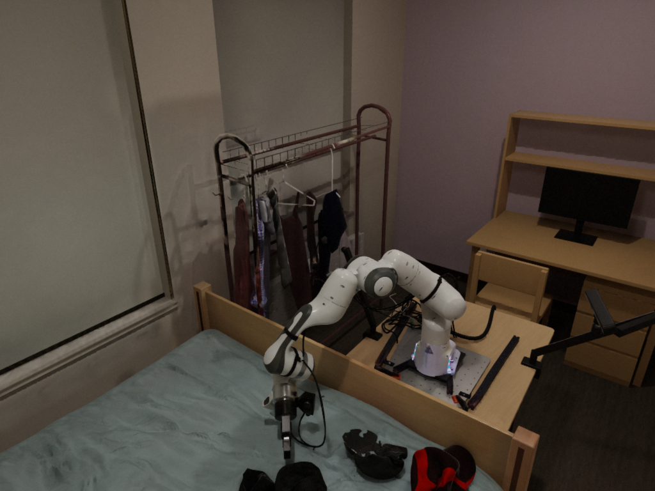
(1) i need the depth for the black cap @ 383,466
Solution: 5 feet
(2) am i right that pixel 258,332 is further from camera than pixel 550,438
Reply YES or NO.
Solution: NO
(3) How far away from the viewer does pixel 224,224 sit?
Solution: 8 feet
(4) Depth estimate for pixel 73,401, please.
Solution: 7 feet
